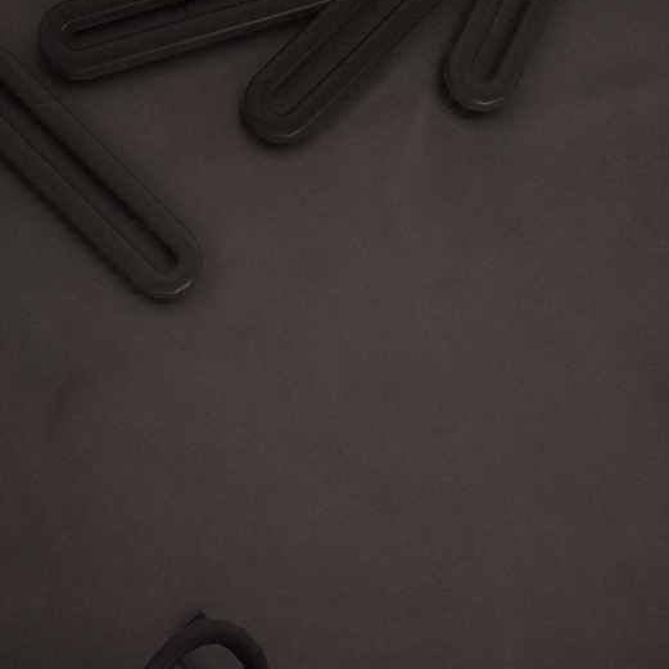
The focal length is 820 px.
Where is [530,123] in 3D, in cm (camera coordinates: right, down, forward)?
(3.8, -4.0, 15.7)

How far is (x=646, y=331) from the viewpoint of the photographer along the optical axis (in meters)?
0.157

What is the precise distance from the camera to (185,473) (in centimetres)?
15.5

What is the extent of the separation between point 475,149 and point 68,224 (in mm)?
78

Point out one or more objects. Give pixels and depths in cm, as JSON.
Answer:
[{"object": "oval link", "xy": [90, 154], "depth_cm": 15.1}]

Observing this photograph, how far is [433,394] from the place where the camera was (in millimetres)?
156

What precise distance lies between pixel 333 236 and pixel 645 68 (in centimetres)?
6.8

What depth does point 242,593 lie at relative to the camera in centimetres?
15.4

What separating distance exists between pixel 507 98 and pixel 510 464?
0.069 meters

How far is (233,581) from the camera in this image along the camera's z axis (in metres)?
0.154

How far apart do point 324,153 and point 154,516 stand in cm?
7.6

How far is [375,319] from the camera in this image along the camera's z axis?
15.6 cm

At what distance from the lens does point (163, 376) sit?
0.508 feet

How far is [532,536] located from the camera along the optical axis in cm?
15.6

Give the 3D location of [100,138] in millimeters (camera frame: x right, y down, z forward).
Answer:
(-44, -37, 155)
